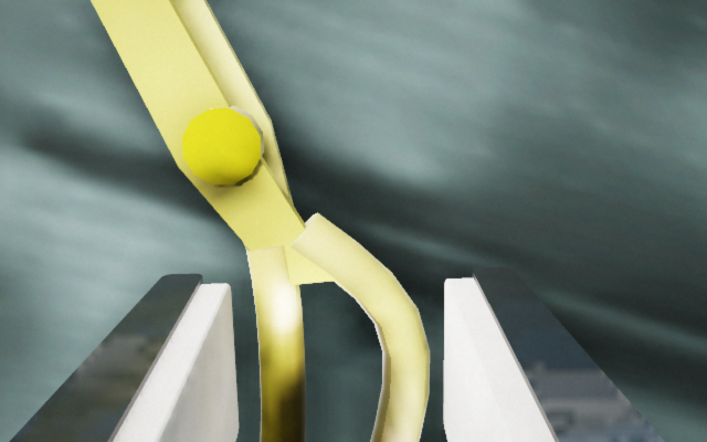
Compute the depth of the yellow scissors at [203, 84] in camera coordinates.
Approx. 3 inches

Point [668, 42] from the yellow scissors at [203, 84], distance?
Approx. 2 inches

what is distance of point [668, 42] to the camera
Approx. 4 inches

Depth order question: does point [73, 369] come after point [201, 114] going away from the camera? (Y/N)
Y

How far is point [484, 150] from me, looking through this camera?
Approx. 4 inches

